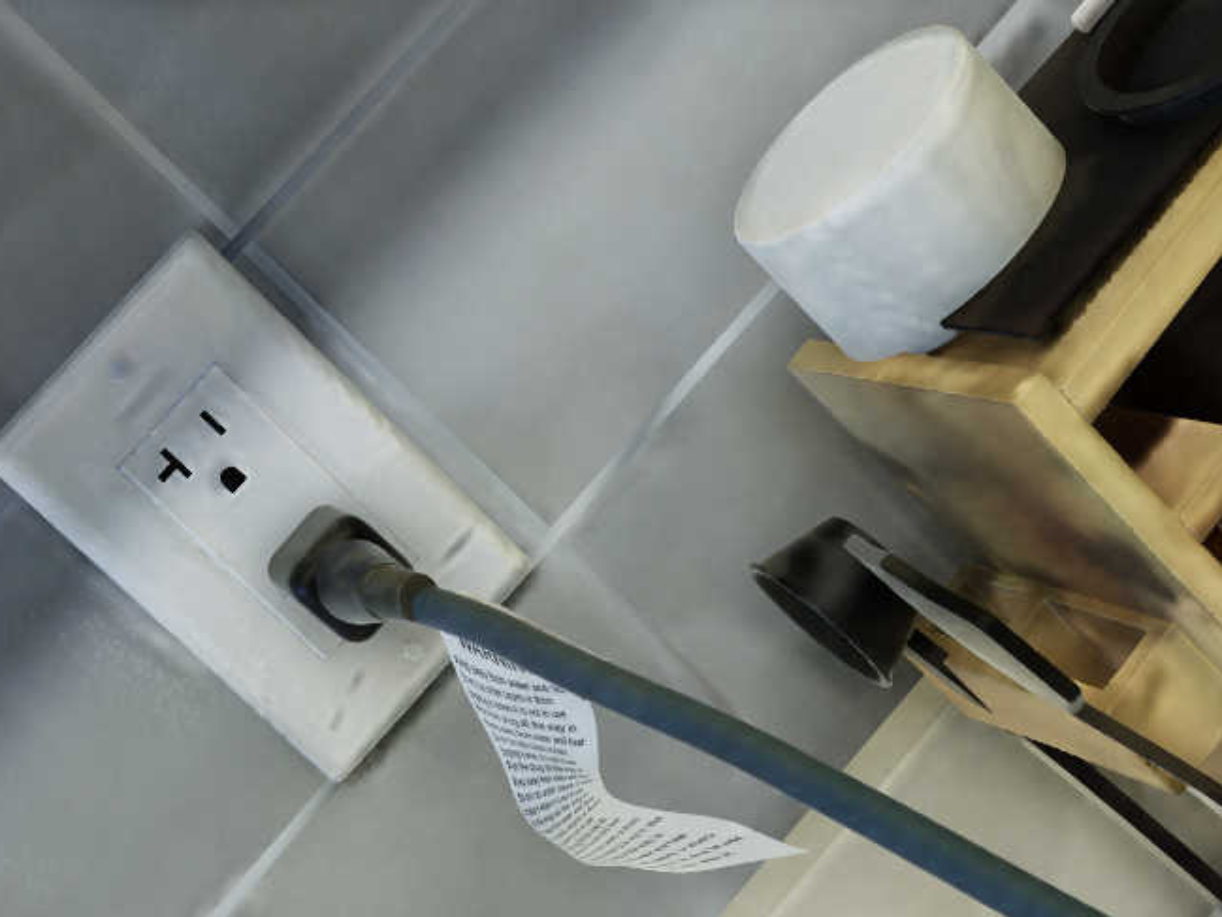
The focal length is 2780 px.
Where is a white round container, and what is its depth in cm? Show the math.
Location: (855, 189)
Opposite edges: (796, 302), (1014, 93)
Apparent size = sqrt((1014 - 796)**2 + (302 - 93)**2) = 302 px
Physical size ~ 6.5 cm
Distance from the camera = focal length * physical size / apparent size = 2780 * 6.5 / 302 = 59.8 cm
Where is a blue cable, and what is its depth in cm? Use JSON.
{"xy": [964, 857], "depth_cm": 48.0}
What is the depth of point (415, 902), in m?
0.67
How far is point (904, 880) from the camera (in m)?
0.69
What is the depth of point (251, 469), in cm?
63.9
